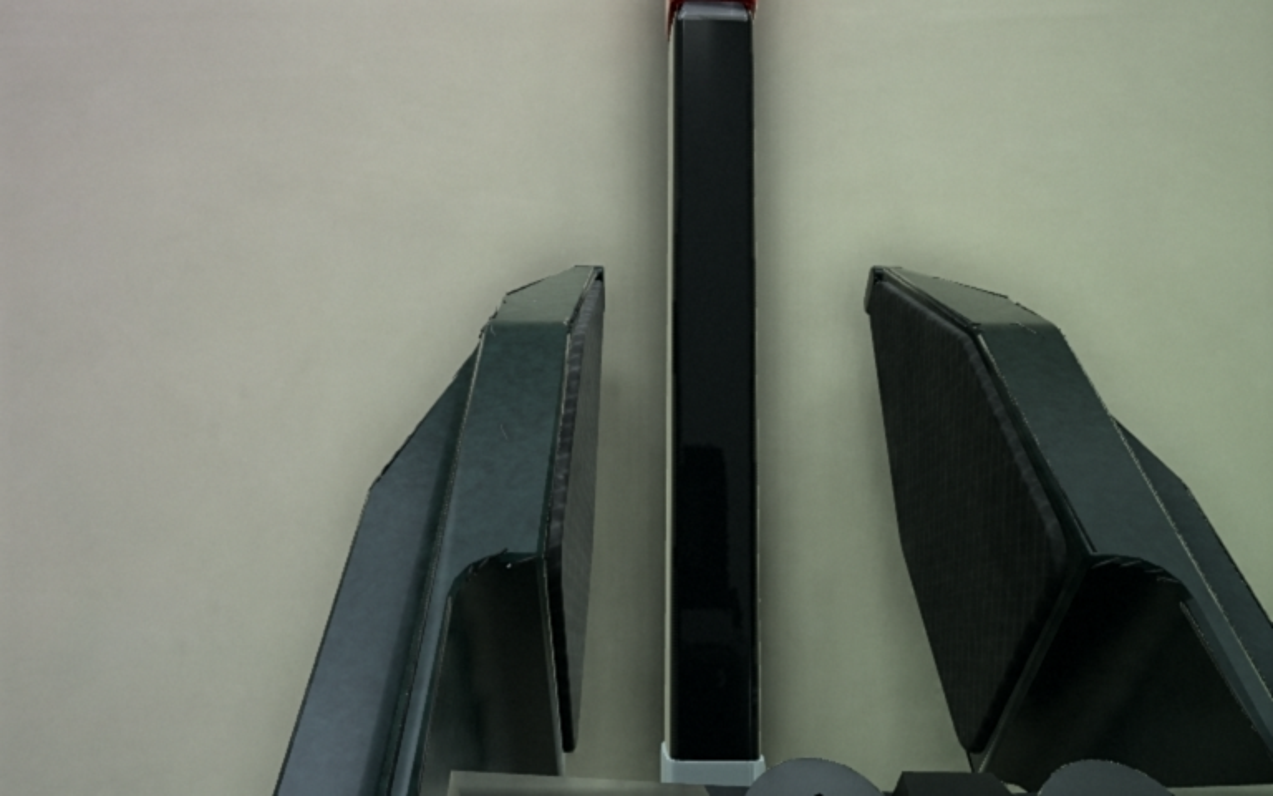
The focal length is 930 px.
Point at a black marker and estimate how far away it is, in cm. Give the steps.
Position in the image: (718, 649)
Edges: (666, 380), (757, 380)
Size in the image = 757 - 666 = 91 px
Actual size ≈ 1.0 cm
Depth = focal length * actual size / size in the image = 930 * 1.0 / 91 = 10.2 cm
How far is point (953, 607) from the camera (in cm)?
7.9
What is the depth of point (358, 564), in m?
0.066
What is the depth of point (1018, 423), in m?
0.069
